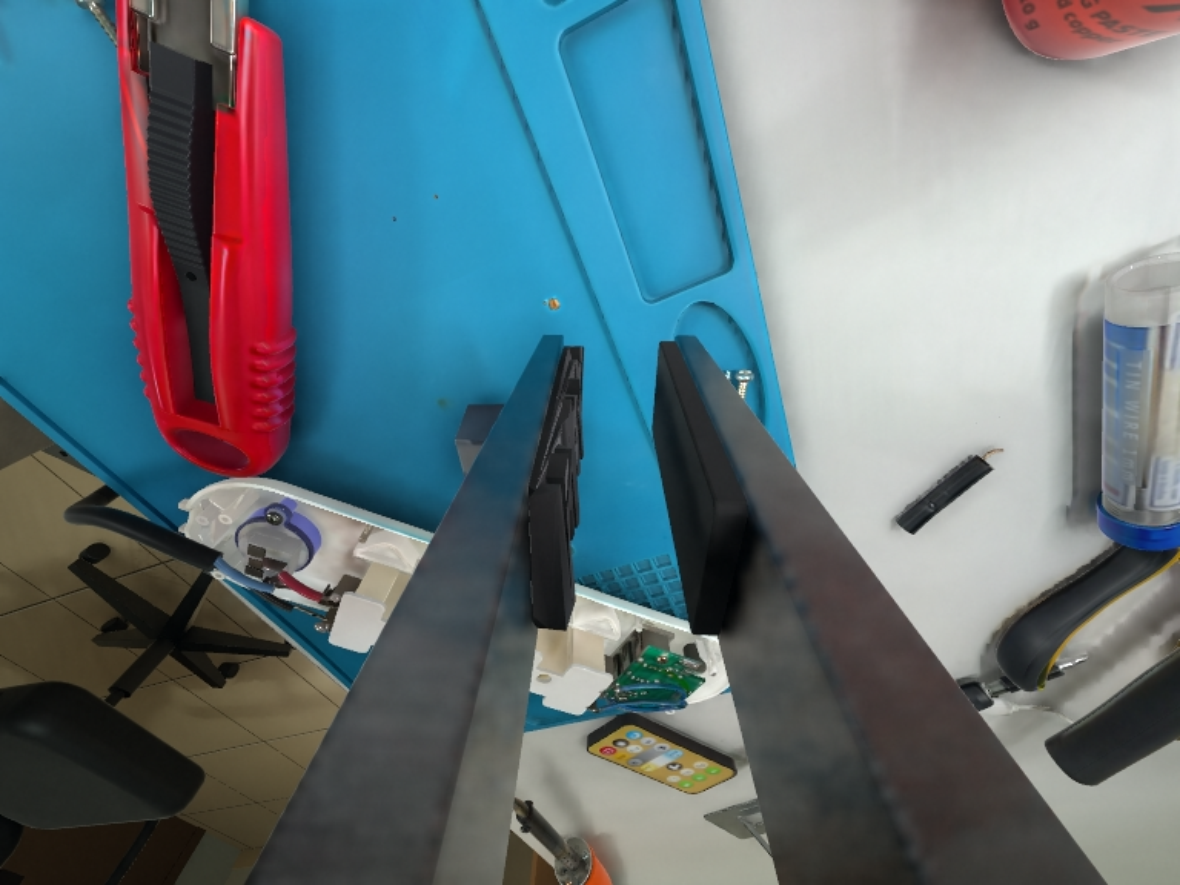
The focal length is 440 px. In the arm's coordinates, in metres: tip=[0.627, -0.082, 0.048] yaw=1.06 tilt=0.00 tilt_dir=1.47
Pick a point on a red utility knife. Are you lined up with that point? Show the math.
Red utility knife: pixel (228, 66)
Going straight down, the gripper lands at: (612, 320)
Error right in the picture ≈ -0.078 m
Error up in the picture ≈ 0.054 m
Picture right, in the arm's axes = (cos(yaw), sin(yaw)) = (cos(1.06), sin(1.06)) = (0.489, 0.872)
Picture up, in the arm's axes = (-sin(yaw), cos(yaw)) = (-0.872, 0.489)
Move = error right × picture right + error up × picture up = -0.078 × (0.489, 0.872) + 0.054 × (-0.872, 0.489) = (-0.085, -0.042) m
New position = tip + move = (0.627, -0.082) + (-0.085, -0.042) = (0.542, -0.124) m
Length of the move = √((-0.085)² + (-0.042)²) = 0.095 m
Lined up (within 0.02 m)? 0.095 ≥ 0.02, so no
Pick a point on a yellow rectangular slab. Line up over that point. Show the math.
Yellow rectangular slab: pixel (672, 750)
Going straight down, the gripper lands at: (612, 320)
Error right in the picture ≈ 0.039 m
Error up in the picture ≈ -0.238 m
Picture right, in the arm's axes = (cos(yaw), sin(yaw)) = (cos(1.06), sin(1.06)) = (0.489, 0.872)
Picture up, in the arm's axes = (-sin(yaw), cos(yaw)) = (-0.872, 0.489)
Move = error right × picture right + error up × picture up = 0.039 × (0.489, 0.872) + (-0.238) × (-0.872, 0.489) = (0.227, -0.082) m
New position = tip + move = (0.627, -0.082) + (0.227, -0.082) = (0.854, -0.164) m
Length of the move = √(0.227² + (-0.082)²) = 0.241 m
Lined up to begin with (within 0.02 m)? 0.241 ≥ 0.02, so no
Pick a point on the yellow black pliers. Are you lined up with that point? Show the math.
Yellow black pliers: pixel (1125, 567)
Going straight down, the gripper lands at: (612, 320)
Error right in the picture ≈ 0.193 m
Error up in the picture ≈ -0.090 m
Picture right, in the arm's axes = (cos(yaw), sin(yaw)) = (cos(1.06), sin(1.06)) = (0.489, 0.872)
Picture up, in the arm's axes = (-sin(yaw), cos(yaw)) = (-0.872, 0.489)
Move = error right × picture right + error up × picture up = 0.193 × (0.489, 0.872) + (-0.090) × (-0.872, 0.489) = (0.173, 0.124) m
New position = tip + move = (0.627, -0.082) + (0.173, 0.124) = (0.800, 0.042) m
Length of the move = √(0.173² + 0.124²) = 0.213 m
Lined up (within 0.02 m)? 0.213 ≥ 0.02, so no
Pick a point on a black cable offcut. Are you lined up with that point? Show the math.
Black cable offcut: pixel (977, 467)
Going straight down, the gripper lands at: (612, 320)
Error right in the picture ≈ 0.124 m
Error up in the picture ≈ -0.049 m
Picture right, in the arm's axes = (cos(yaw), sin(yaw)) = (cos(1.06), sin(1.06)) = (0.489, 0.872)
Picture up, in the arm's axes = (-sin(yaw), cos(yaw)) = (-0.872, 0.489)
Move = error right × picture right + error up × picture up = 0.124 × (0.489, 0.872) + (-0.049) × (-0.872, 0.489) = (0.103, 0.084) m
New position = tip + move = (0.627, -0.082) + (0.103, 0.084) = (0.730, 0.002) m
Length of the move = √(0.103² + 0.084²) = 0.133 m
Lined up (within 0.02 m)? 0.133 ≥ 0.02, so no
